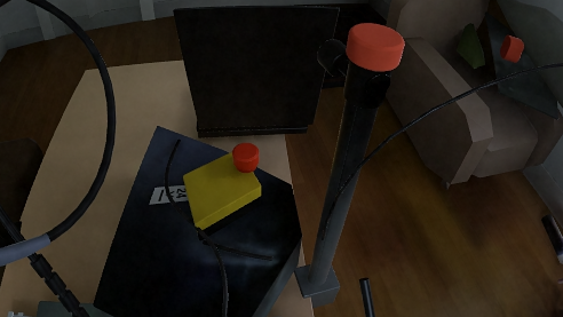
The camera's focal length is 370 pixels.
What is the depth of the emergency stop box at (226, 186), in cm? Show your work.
Real size ≈ 9.4 cm
Edge pixels: (212, 161), (243, 216)
Apparent size = sqrt((243 - 212)^2 + (216 - 161)^2) = 63 px
Distance from the camera = focal length * real size / apparent size = 370 * 9.4 / 63 = 55.2 cm
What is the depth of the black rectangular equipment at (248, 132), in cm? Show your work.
Real size ≈ 26.1 cm
Edge pixels: (198, 135), (307, 130)
Apparent size = sqrt((307 - 198)^2 + (135 - 130)^2) = 109 px
Distance from the camera = focal length * real size / apparent size = 370 * 26.1 / 109 = 88.6 cm
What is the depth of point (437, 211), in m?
1.67
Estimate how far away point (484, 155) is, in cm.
158.9
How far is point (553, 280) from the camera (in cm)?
140.7
